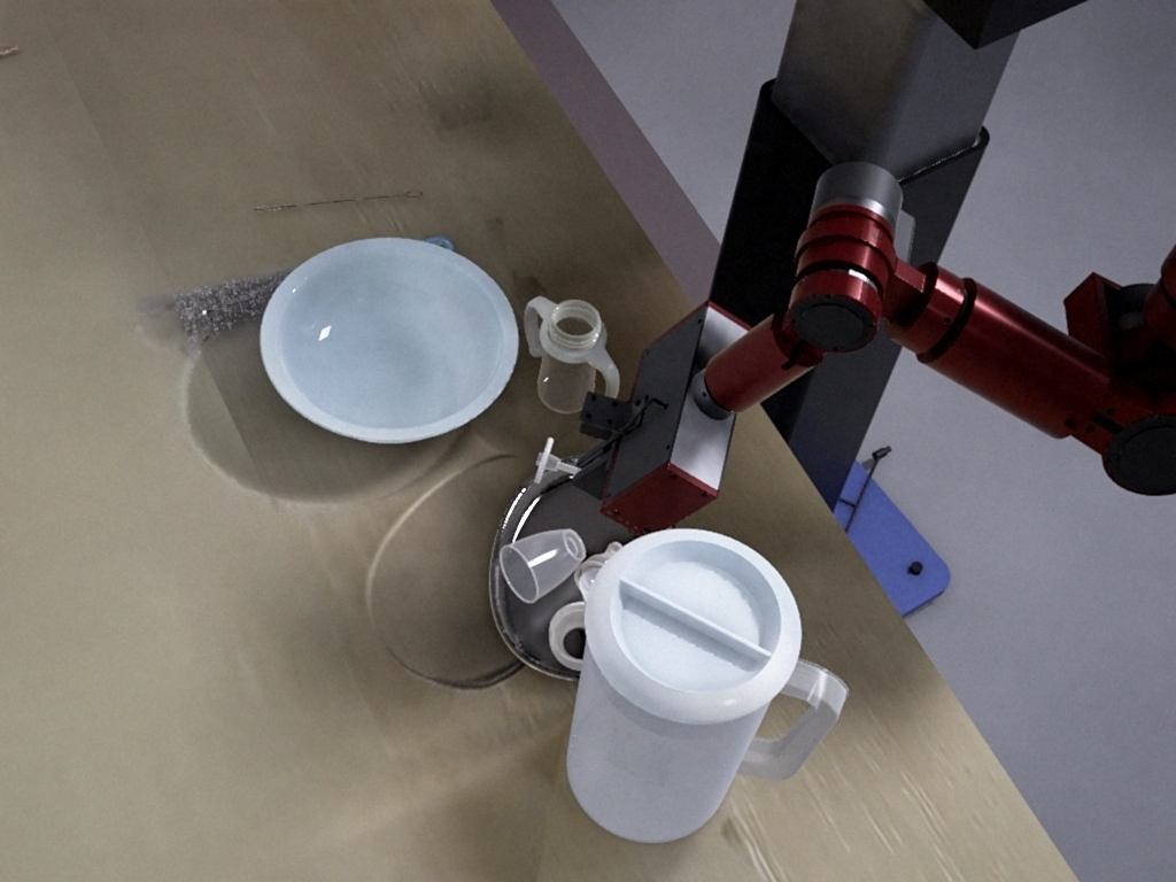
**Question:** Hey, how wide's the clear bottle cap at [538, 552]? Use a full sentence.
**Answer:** The clear bottle cap at [538, 552] is approximately 4 cm in width.

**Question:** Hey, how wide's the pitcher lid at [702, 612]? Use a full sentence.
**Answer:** The pitcher lid at [702, 612] is approximately 13 cm in width.

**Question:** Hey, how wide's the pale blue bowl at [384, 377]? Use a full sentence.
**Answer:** The pale blue bowl at [384, 377] is approximately 20 cm in width.

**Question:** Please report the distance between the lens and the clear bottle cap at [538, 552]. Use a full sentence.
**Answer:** The clear bottle cap at [538, 552] lies at roughly 124 cm from the camera.

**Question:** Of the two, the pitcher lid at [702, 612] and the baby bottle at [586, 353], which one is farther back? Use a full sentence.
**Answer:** Of the pair the pitcher lid at [702, 612] and the baby bottle at [586, 353], the one farther out is the baby bottle.

